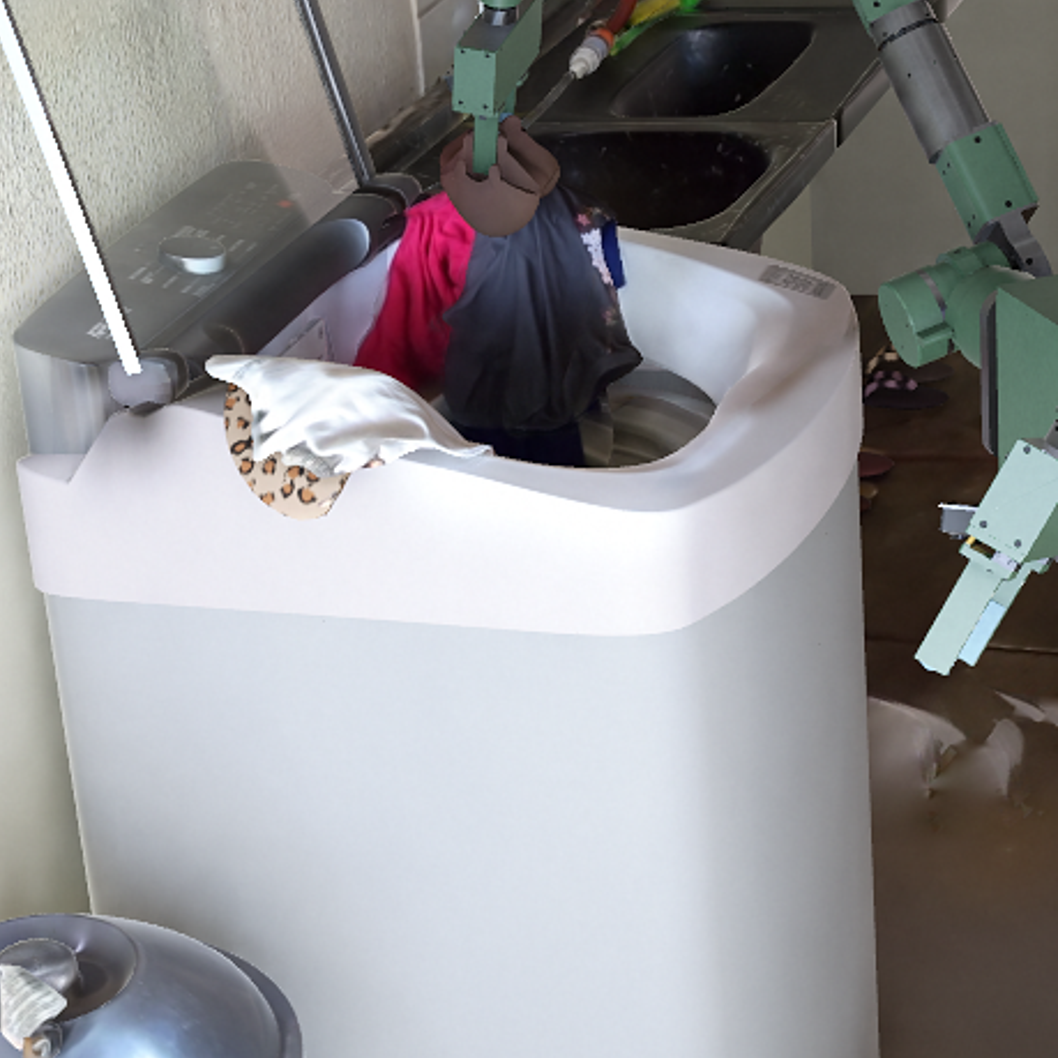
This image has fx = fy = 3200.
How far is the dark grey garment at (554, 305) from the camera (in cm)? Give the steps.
Physical size ≈ 18.0 cm
Opposite edges: (447, 324), (617, 295)
Size in the image = √((617 − 447)² + (324 − 295)²) = 172 px
Distance from the camera = focal length × physical size ÷ size in the image = 3200 × 18.0 ÷ 172 = 334.9 cm
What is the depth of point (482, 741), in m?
2.98
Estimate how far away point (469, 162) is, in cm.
328.7
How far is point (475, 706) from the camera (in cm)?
296.2
